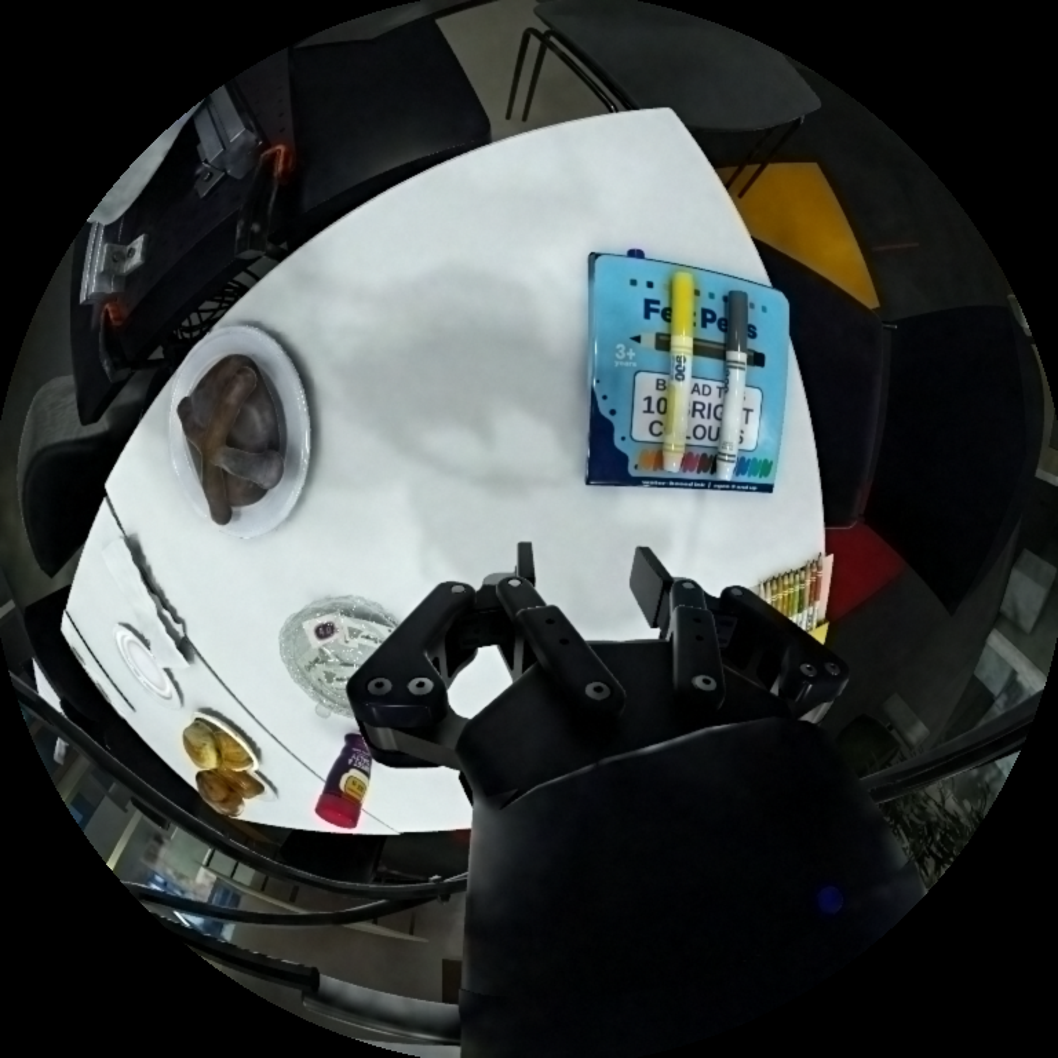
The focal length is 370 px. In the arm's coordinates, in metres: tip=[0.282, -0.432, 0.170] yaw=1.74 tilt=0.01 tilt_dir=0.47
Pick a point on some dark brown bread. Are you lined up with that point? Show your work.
Dark brown bread: at (227, 460)
Spot straight below the gripper: (560, 493)
Gap right in the picture ≈ -0.250 m
Gap up in the picture ≈ 0.035 m
Picture right, in the arm's axes = (cos(yaw), sin(yaw)) = (cos(1.74), sin(1.74)) = (-0.168, 0.986)
Picture up, in the arm's axes = (-sin(yaw), cos(yaw)) = (-0.986, -0.168)
Move = gap right · picture right + gap up · picture up = -0.250 · (-0.168, 0.986) + 0.035 · (-0.986, -0.168) = (0.007, -0.252) m
Goal = tip + move = (0.282, -0.432) + (0.007, -0.252) = (0.289, -0.684) m
Length of the move = √(0.007² + (-0.252)²) = 0.252 m
Lined up (within 0.02 m)? 0.252 ≥ 0.02, so no
